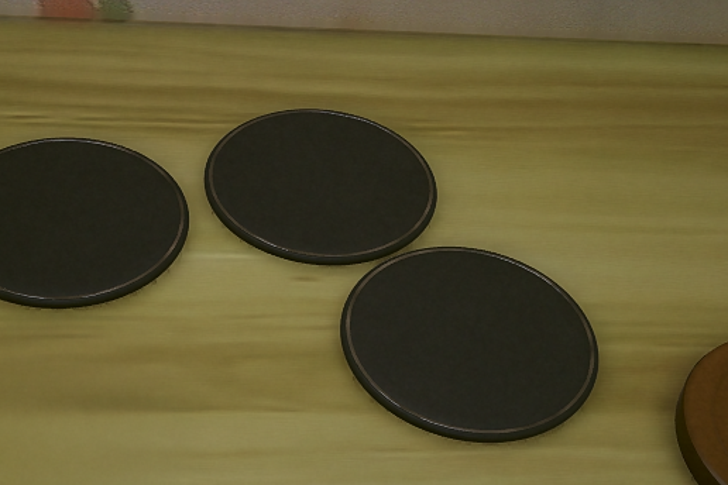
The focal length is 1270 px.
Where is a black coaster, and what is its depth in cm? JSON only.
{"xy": [360, 193], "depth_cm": 59.9}
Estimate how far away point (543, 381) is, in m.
0.527
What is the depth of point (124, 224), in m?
0.568
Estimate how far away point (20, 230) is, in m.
0.558
